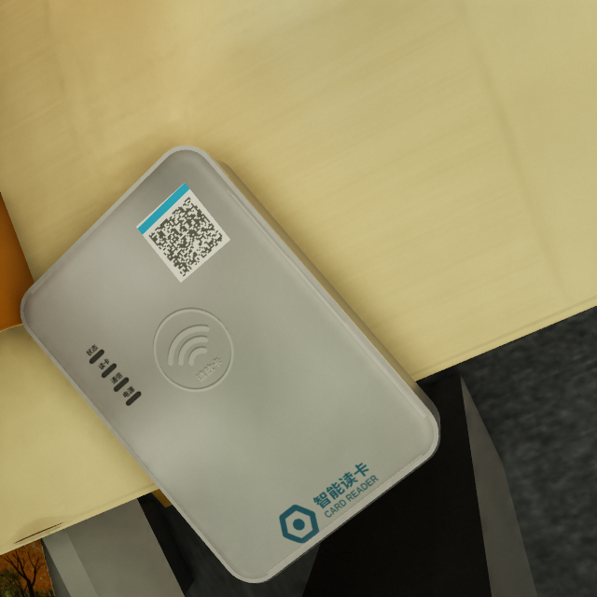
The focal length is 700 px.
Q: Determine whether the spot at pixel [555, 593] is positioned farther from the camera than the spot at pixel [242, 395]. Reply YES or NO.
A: YES.
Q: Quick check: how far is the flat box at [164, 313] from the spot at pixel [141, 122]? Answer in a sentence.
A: The distance is about 68 millimeters.
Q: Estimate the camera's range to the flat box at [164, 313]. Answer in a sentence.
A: That's 222 millimeters.
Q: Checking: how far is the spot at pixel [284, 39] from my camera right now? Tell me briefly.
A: 225 millimeters, roughly.
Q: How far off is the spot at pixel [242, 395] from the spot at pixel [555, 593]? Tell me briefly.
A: Around 922 millimeters.
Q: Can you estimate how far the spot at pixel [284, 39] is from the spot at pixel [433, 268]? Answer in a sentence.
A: They're about 88 millimeters apart.
